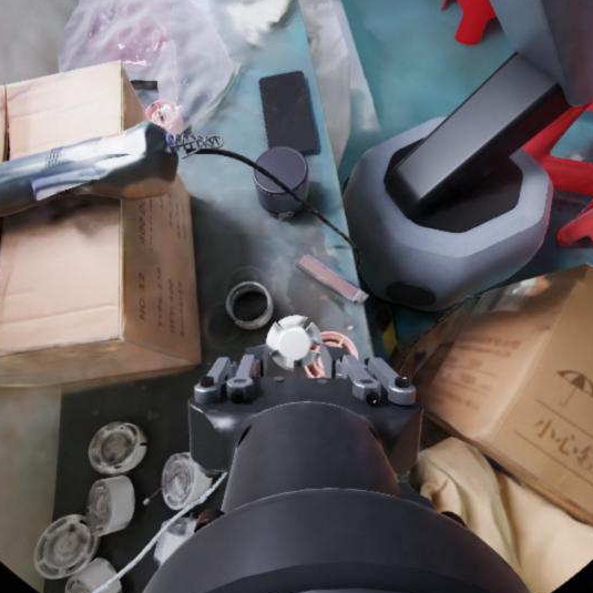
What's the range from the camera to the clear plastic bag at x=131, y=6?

51.5 centimeters

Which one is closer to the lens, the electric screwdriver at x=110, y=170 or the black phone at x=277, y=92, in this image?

the electric screwdriver

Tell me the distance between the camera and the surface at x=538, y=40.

54.8 centimeters

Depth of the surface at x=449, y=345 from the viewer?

95.3 centimeters

